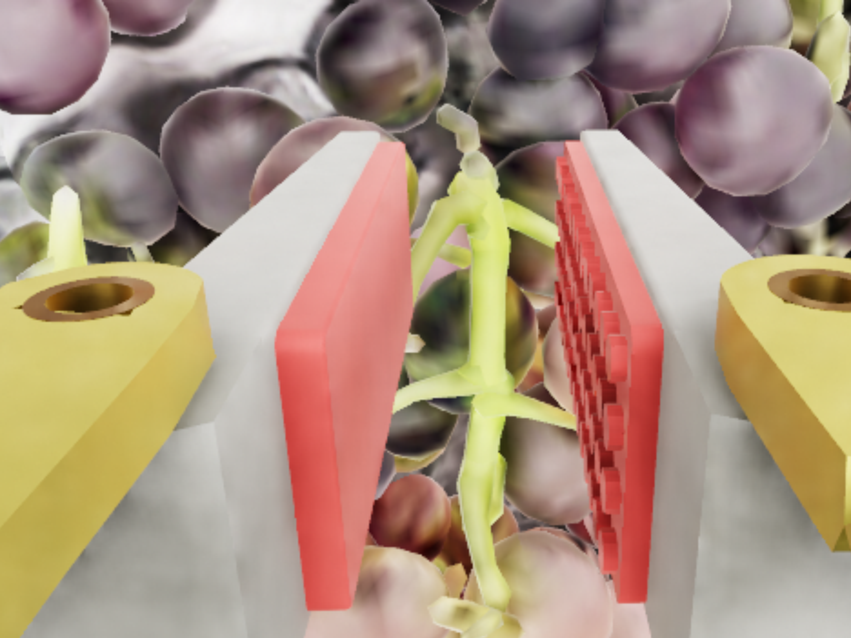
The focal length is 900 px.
Prompt: Quick sanity check: is the spot at <502, 244> closer than 5 cm to the end effector tips?
Response: Yes

Prompt: I need to line up with the spot at <539, 75>. How far sideways, in cm? Count left as positive.
Response: -0.9

Prompt: If the gripper moves 1.3 cm in the direction it points, is it still short of the spot at <433, 368>, or not?
Response: Yes

Prompt: State the lateral offset of the spot at <433, 368> with respect to the gripper tips. Measure in cm. Positive means left.
Response: +0.9

Prompt: How far away from the viewer does the spot at <539, 75> sit, in cm?
Response: 15.2

Prompt: Check the wrist cam and decide if the hand goes up or down to aim at the spot at <539, 75>.
Response: up

Prompt: On the wrist camera, does the arm need to shift up or down to be pointed dead at the spot at <433, 368>?
Response: down

